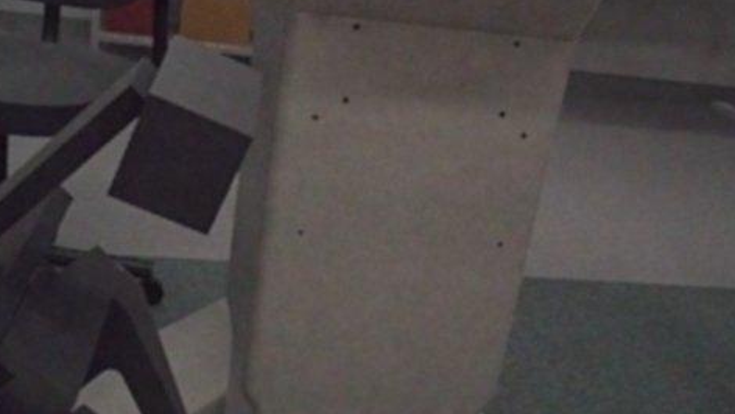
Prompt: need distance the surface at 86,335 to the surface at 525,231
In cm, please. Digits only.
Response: 45.2

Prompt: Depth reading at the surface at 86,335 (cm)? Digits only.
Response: 23.6

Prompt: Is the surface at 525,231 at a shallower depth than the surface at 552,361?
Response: yes

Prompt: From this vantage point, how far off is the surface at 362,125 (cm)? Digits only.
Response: 60.0

